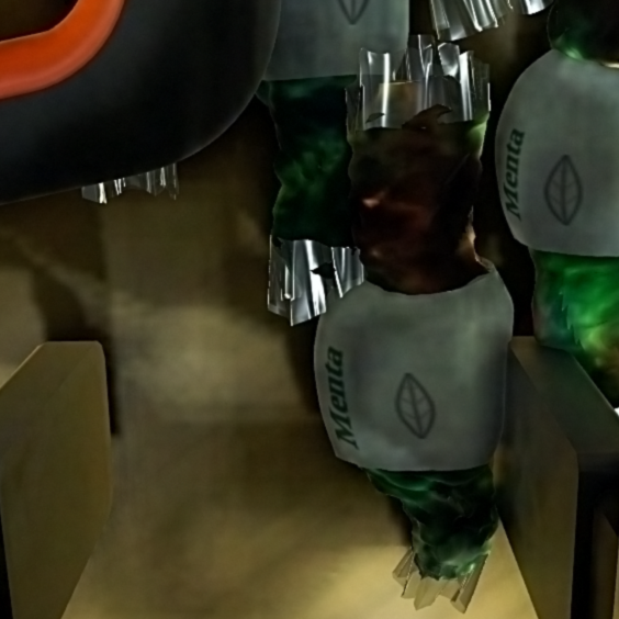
is pixel [23, 271] further away than 6 centimeters from cam
Return a boolean.
True
Compare the depth of pixel [352, 29] and pixel [48, 200]; which is closer to the camera? Reply in plain English.
pixel [352, 29]
Along the viewing direction, how far away is pixel [224, 529]? Reply in plain English.
Depth: 12.2 centimeters.
